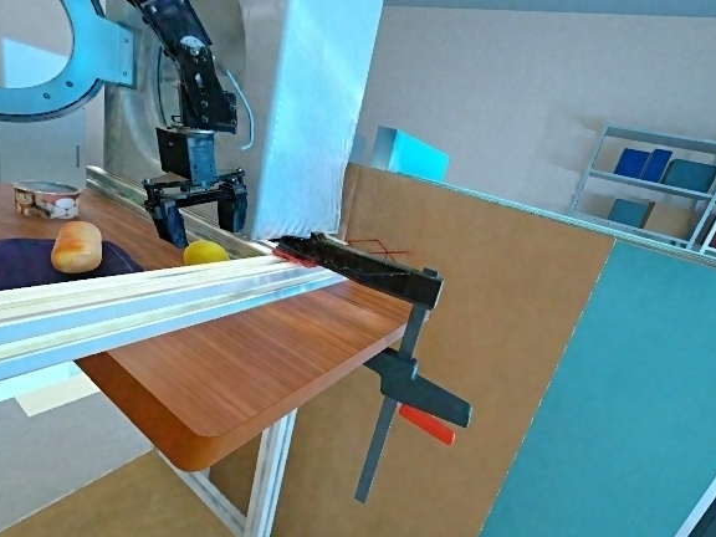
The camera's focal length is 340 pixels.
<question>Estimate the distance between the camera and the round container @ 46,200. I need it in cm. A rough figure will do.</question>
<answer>It's about 45 cm away.</answer>
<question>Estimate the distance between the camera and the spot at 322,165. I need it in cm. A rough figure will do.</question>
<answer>It's about 47 cm away.</answer>
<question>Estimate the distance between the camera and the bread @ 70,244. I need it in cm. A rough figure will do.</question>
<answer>It's about 31 cm away.</answer>
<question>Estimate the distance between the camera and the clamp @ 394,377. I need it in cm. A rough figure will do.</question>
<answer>It's about 37 cm away.</answer>
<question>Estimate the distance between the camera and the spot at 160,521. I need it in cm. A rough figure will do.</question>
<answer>It's about 72 cm away.</answer>
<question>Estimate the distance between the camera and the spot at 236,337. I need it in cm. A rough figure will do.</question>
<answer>It's about 30 cm away.</answer>
